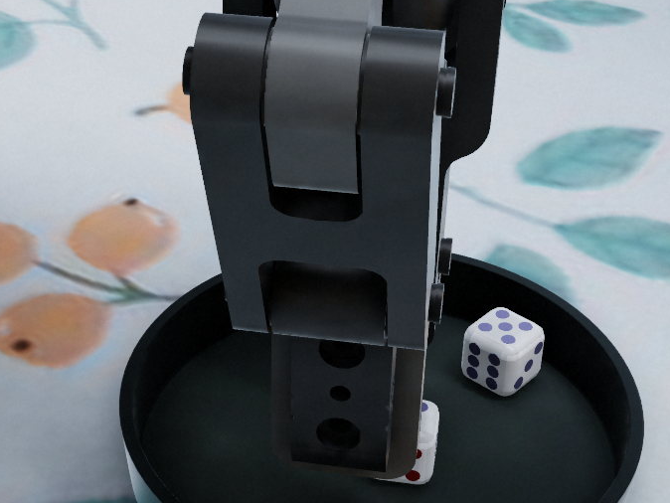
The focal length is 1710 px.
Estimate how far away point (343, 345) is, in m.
0.240
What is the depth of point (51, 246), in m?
0.339
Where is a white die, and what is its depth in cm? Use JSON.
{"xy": [503, 334], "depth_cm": 29.0}
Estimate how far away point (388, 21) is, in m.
0.202
